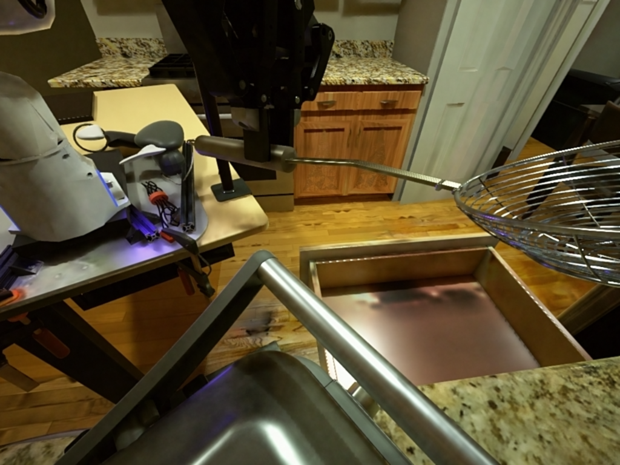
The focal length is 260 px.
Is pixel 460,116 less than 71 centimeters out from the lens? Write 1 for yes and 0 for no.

0

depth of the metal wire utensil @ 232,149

23.0 centimeters

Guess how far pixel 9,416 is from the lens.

102.0 centimeters

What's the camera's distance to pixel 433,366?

50.3 centimeters

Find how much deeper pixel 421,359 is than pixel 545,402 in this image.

20.7 centimeters

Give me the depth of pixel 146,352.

120.9 centimeters

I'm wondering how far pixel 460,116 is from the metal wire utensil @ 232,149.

189.8 centimeters

